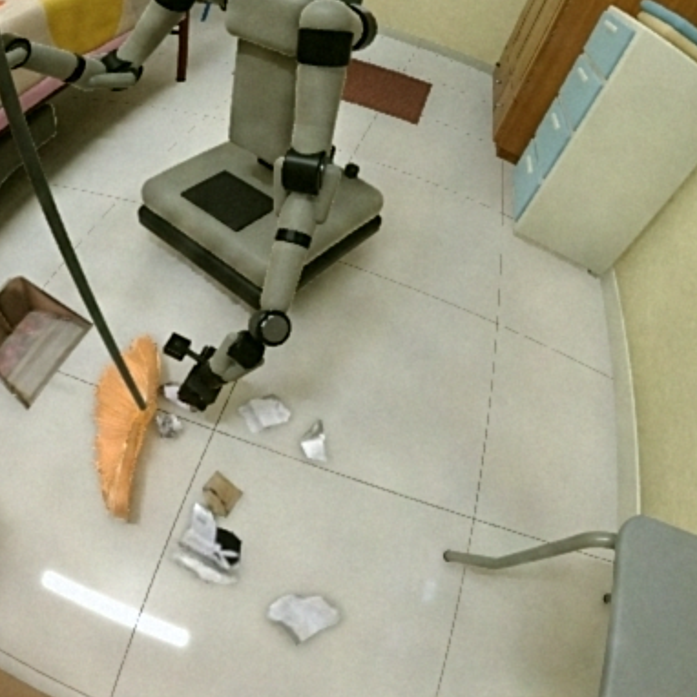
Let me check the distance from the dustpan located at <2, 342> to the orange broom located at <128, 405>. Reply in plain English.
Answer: Straight line: 41.3 cm.
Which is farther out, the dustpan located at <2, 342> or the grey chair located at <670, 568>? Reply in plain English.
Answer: The dustpan, I'd say.
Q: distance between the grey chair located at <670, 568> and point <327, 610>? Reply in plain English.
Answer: Roughly 60.6 cm in a straight line.
